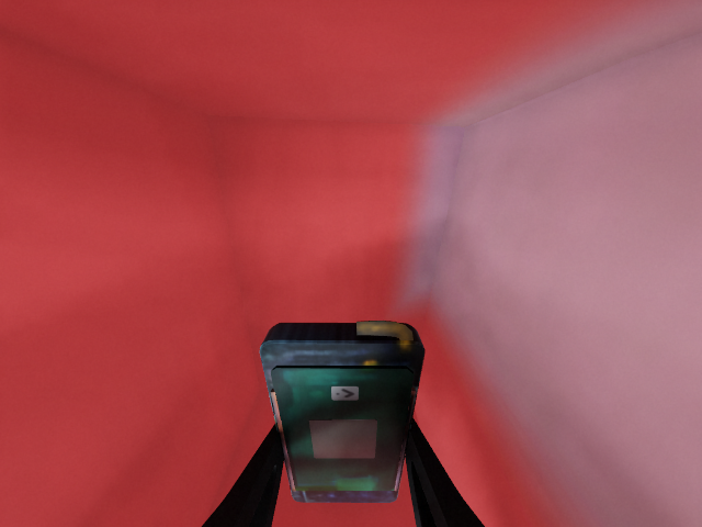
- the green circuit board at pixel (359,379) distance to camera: 0.073 meters
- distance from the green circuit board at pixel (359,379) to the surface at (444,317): 0.078 meters
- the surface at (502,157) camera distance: 0.084 meters
